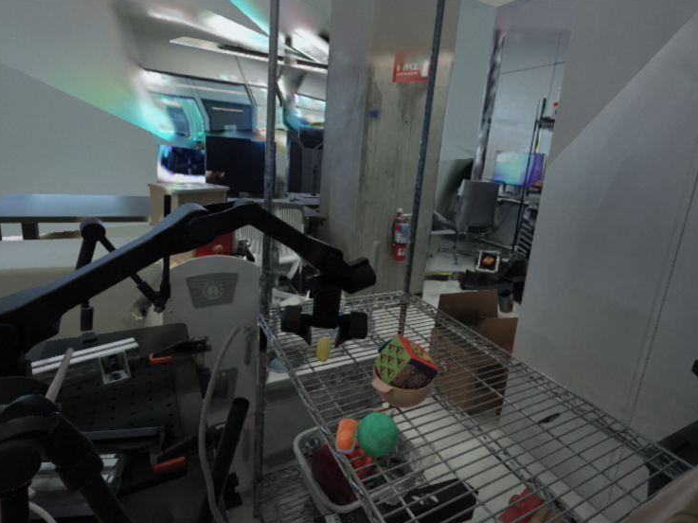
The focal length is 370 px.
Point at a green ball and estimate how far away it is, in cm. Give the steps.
Position in the image: (379, 432)
Edges: (357, 434), (397, 434)
Size in pixels = 397 - 357 = 40 px
Actual size ~ 6.4 cm
Distance = focal length * actual size / size in pixels = 370 * 6.4 / 40 = 59.2 cm
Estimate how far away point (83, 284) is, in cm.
50.8
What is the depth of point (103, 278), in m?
0.520
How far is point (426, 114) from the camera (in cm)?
116.5
